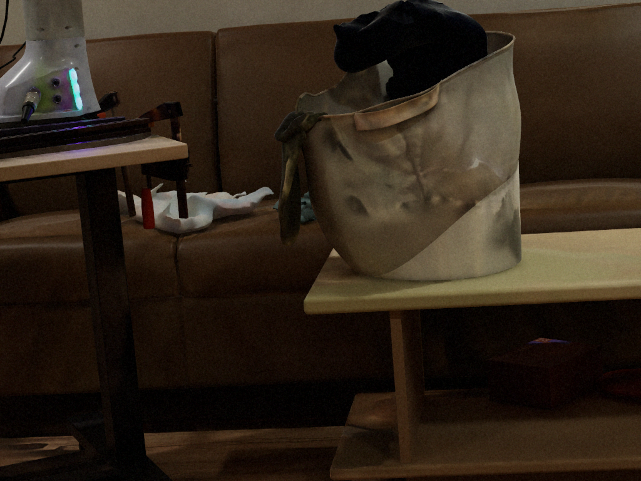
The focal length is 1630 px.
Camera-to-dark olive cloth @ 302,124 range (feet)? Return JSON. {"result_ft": 9.2}
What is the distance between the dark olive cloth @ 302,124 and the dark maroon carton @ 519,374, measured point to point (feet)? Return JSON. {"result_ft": 2.4}
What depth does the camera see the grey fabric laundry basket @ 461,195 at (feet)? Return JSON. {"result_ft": 9.4}
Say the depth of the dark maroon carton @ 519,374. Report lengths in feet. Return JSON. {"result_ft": 10.5}
